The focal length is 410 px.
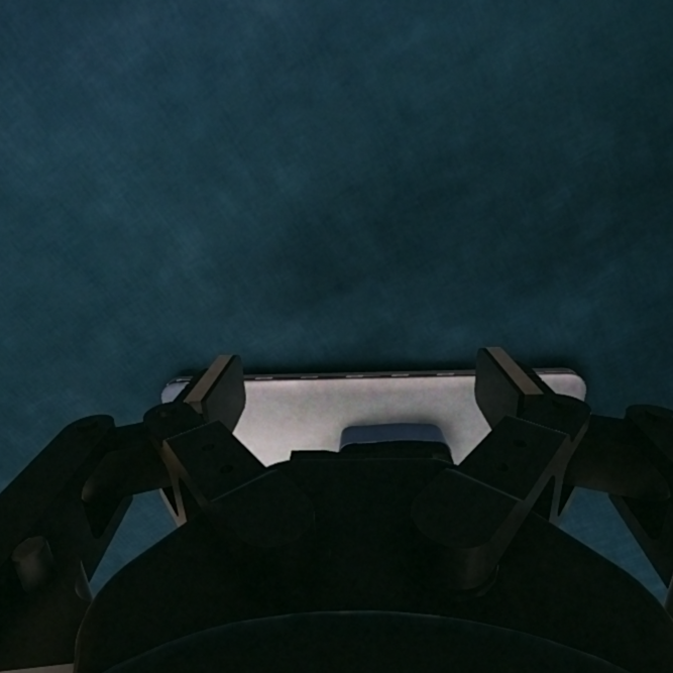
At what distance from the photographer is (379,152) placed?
0.171 metres

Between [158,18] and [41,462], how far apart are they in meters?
0.164

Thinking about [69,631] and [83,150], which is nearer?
[69,631]

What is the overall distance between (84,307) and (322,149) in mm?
141

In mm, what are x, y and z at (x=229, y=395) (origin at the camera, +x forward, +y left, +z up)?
(135, 36, -20)

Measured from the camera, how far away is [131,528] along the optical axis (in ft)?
0.858

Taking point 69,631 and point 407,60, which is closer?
point 69,631

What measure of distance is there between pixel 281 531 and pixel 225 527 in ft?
0.033

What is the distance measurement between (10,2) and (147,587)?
0.214m

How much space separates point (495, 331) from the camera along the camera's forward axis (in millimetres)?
202

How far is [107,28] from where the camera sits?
0.156 meters

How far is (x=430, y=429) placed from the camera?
0.201 m

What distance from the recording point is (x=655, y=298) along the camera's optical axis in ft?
0.634

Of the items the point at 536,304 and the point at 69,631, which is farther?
the point at 536,304

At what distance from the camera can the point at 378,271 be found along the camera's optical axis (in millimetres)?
191

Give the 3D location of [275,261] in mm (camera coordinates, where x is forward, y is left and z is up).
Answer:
(191, 29, 35)

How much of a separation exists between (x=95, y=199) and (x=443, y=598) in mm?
202

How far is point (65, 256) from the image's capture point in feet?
0.630

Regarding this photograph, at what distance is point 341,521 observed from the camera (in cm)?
7.1

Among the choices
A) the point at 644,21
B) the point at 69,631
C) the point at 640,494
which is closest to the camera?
the point at 69,631

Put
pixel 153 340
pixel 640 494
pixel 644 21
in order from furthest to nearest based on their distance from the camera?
pixel 153 340, pixel 644 21, pixel 640 494

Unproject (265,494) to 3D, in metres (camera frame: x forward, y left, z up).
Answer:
(0.065, 0.011, -0.025)

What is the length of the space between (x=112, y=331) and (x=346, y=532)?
7.28 inches
